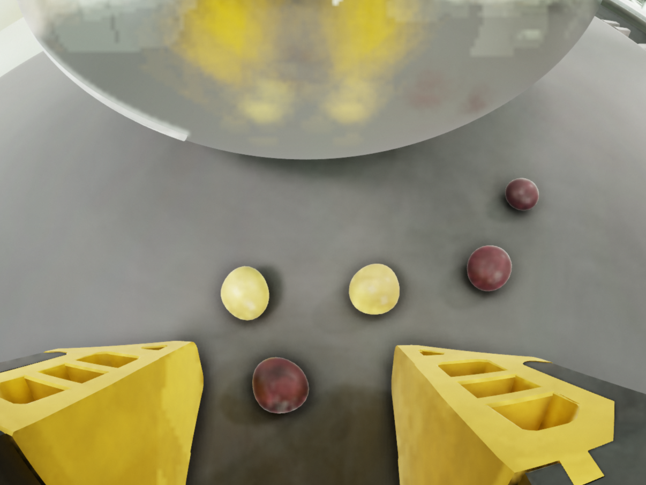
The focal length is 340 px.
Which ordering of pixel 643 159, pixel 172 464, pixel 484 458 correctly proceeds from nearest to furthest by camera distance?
pixel 484 458 < pixel 172 464 < pixel 643 159

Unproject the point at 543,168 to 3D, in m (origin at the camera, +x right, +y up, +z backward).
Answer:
(0.104, 0.035, -0.135)

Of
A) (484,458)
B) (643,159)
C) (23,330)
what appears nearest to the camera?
(484,458)

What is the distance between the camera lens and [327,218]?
0.389ft

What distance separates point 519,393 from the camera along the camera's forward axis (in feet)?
0.128

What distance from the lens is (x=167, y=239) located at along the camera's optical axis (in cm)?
11.4

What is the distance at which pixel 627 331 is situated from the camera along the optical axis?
0.090m

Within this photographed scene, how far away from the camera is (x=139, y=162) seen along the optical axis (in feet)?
0.452

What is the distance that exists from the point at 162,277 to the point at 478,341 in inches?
4.04

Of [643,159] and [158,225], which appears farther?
[643,159]

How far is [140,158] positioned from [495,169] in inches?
6.24

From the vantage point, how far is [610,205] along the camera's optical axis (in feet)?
0.406

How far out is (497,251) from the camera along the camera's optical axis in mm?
96

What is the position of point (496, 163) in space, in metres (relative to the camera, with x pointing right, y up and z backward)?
(0.077, 0.035, -0.135)

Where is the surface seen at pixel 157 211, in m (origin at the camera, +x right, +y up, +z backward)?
(-0.064, 0.012, -0.121)

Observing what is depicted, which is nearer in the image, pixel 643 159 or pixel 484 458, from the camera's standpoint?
pixel 484 458

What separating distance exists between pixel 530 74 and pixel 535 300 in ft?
0.243

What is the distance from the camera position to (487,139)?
145mm

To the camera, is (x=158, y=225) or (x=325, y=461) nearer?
(x=325, y=461)

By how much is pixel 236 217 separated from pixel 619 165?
0.671 feet

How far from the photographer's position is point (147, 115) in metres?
0.068

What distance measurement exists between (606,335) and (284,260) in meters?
0.119

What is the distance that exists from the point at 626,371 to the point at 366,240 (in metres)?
0.109
